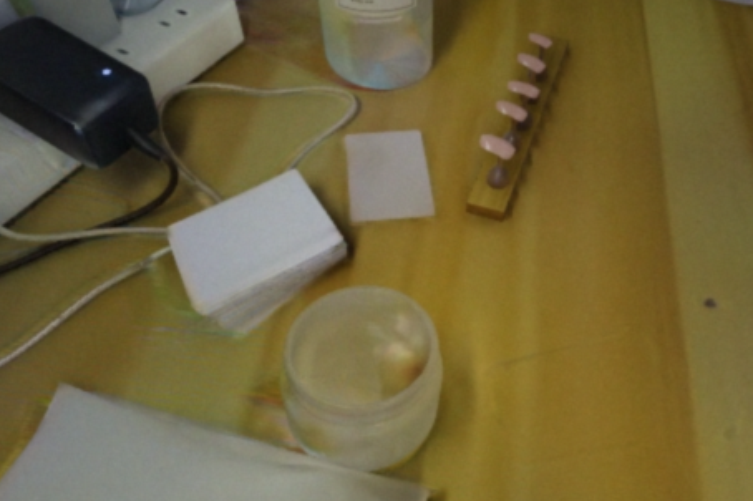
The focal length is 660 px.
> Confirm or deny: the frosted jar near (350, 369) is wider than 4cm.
Yes
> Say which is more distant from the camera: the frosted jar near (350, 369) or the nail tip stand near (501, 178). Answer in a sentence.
The nail tip stand is deeper.
